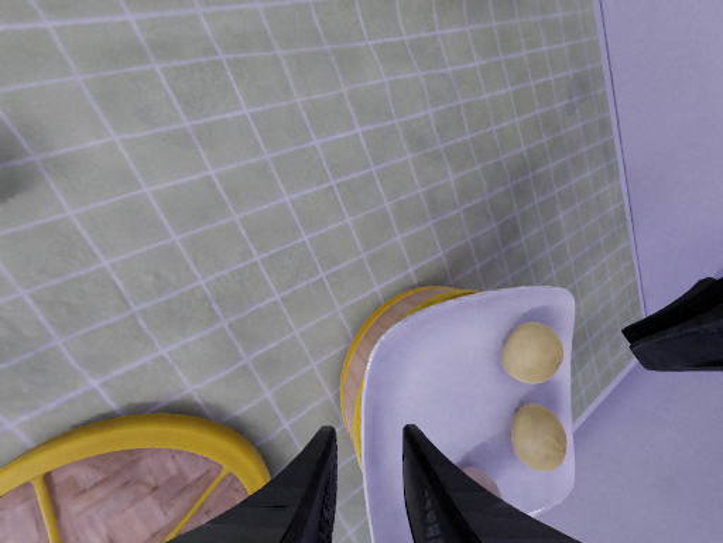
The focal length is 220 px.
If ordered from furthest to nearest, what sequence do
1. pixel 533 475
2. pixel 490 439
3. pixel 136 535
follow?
pixel 533 475 > pixel 490 439 > pixel 136 535

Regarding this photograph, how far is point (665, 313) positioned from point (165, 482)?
1.399 ft

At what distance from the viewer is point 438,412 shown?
19.5 centimetres

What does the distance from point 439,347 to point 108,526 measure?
26.6cm

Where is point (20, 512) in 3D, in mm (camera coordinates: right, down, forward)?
(-218, 154, 143)

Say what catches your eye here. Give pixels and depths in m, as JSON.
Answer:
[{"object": "yellow steamed bun", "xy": [540, 358], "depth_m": 0.183}]

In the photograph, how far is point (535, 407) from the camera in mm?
215

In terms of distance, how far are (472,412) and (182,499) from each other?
0.246m

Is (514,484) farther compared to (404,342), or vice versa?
(514,484)

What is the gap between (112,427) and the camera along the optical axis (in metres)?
0.163

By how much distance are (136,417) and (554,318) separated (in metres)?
0.384

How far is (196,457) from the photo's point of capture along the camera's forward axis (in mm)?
178

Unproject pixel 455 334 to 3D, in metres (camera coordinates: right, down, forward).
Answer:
(0.082, 0.055, 0.196)

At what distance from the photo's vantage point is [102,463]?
15.7cm

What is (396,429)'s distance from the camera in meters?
0.181

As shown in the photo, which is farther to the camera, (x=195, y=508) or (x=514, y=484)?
(x=514, y=484)

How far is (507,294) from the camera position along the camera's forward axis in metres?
0.203

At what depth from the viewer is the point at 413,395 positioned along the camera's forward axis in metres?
0.185
